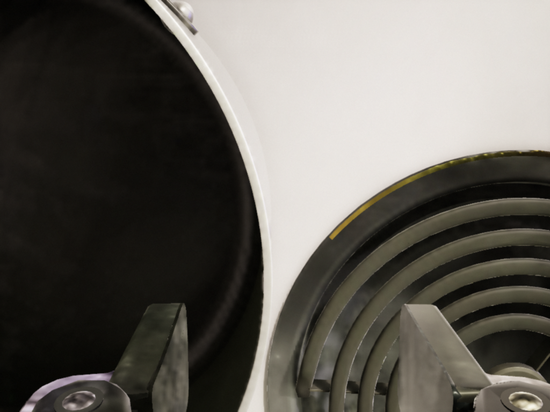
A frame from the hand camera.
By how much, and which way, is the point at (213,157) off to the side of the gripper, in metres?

That's 0.031 m to the left.

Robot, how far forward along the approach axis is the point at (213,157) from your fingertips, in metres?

0.155 m or so.

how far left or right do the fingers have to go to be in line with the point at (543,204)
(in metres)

Approximately 0.118 m to the right.

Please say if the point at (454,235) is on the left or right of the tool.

Going by the photo, right.

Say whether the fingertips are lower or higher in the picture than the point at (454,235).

In the picture, the fingertips appear lower than the point at (454,235).

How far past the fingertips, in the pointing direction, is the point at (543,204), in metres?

Roughly 0.158 m.

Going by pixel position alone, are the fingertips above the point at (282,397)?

Yes.

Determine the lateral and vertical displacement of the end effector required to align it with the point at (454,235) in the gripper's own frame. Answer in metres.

Shift 0.092 m to the right and 0.028 m down.

